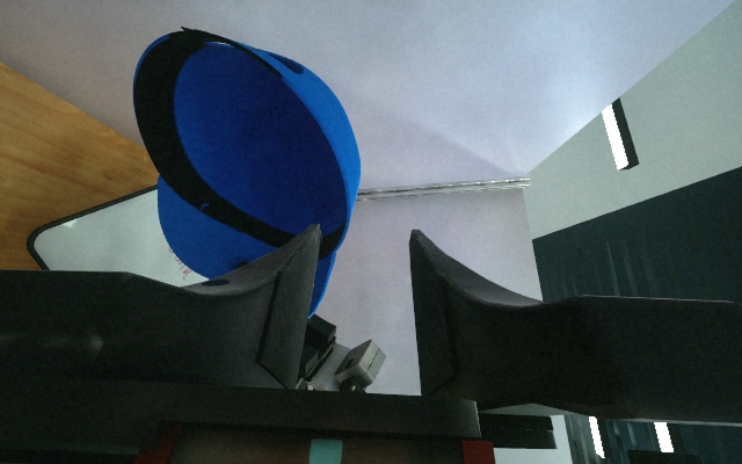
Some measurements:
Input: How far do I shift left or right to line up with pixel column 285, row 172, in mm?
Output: 93 millimetres left, more or less.
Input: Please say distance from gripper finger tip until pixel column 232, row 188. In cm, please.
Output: I'd put it at 21.6 centimetres.
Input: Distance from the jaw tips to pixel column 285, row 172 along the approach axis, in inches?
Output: Roughly 5.6 inches ahead of the tips.
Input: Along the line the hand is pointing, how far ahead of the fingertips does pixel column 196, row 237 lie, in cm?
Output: Approximately 7.1 centimetres.
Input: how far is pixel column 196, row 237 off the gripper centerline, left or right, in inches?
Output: Just about 6.8 inches left.
